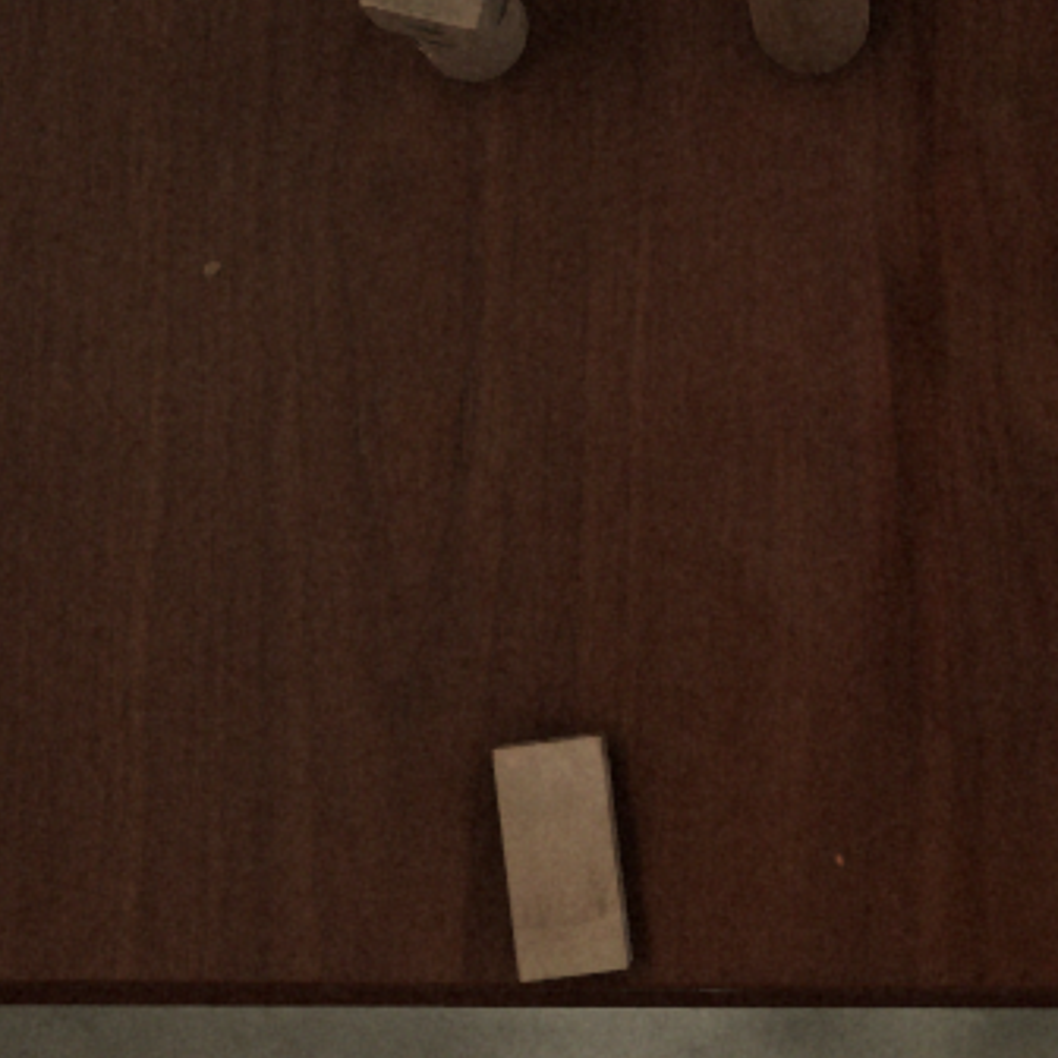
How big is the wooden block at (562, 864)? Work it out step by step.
True size ≈ 6.0 cm
Opposite edges: (548, 740), (576, 975)
Size in the image = √((576 - 548)² + (975 - 740)²) = 237 px
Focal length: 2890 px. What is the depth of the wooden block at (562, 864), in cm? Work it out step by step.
Distance from the camera = focal length · true size / size in the image = 2890 · 6.0 / 237 = 73.2 cm
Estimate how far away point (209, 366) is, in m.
0.766
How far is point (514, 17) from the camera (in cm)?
73.5
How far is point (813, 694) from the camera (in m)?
0.766
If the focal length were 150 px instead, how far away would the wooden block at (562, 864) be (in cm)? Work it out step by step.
Distance from the camera = focal length · true size / size in the image = 150 · 6.0 / 237 = 3.8 cm
